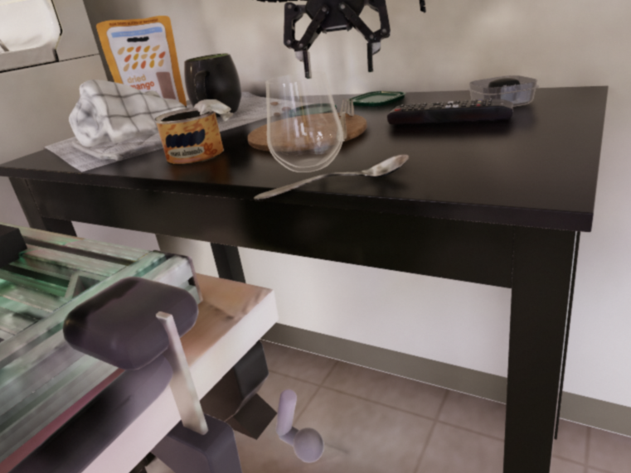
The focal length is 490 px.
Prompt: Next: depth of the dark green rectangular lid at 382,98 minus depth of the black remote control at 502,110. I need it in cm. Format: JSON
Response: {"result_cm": 23.3}

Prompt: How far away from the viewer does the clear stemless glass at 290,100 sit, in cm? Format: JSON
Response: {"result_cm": 53.1}

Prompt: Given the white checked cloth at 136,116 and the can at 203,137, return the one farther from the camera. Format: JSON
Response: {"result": "white checked cloth"}

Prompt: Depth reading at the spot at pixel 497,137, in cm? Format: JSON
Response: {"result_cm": 60.9}

